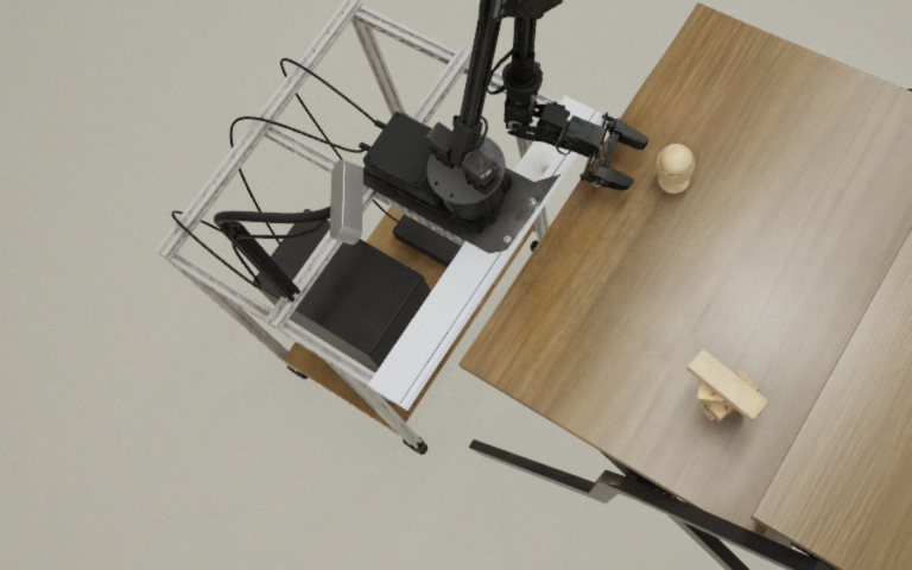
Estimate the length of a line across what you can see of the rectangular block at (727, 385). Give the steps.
Physical span: about 9.6 cm
Endpoints: (694, 358), (761, 412)
Span in the image = sqrt((761 - 694)^2 + (412 - 358)^2) = 86 px
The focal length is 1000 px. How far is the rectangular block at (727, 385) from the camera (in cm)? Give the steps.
Distance = focal length * physical span / span in the image = 1000 * 9.6 / 86 = 111.6 cm
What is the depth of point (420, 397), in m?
1.873
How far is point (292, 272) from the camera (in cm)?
166.8
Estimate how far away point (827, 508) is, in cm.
104.9
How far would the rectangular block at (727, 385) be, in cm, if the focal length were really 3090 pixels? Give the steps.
Distance = focal length * physical span / span in the image = 3090 * 9.6 / 86 = 344.9 cm
